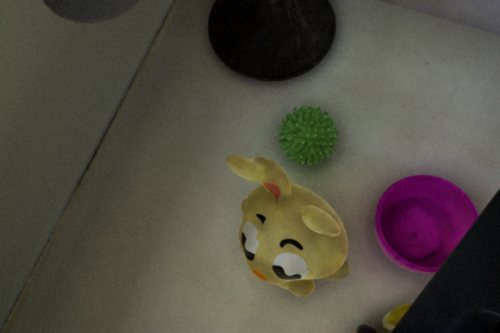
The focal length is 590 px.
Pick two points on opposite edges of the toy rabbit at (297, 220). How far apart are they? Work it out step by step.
Real size ≈ 5.5 cm
Endpoints: (239, 230), (337, 214)
Size in pixels = √((337 − 239)² + (230 − 214)²) = 99 px
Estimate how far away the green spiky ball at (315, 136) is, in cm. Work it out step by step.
Real size ≈ 3.9 cm
Endpoints: (279, 133), (338, 138)
Size in pixels = √((338 − 279)² + (138 − 133)²) = 59 px
Depth = focal length × real size ÷ size in pixels = 590 × 3.9 ÷ 59 = 39.0 cm
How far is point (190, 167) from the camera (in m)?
0.41
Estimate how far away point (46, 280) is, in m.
0.39
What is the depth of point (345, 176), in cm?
39.9
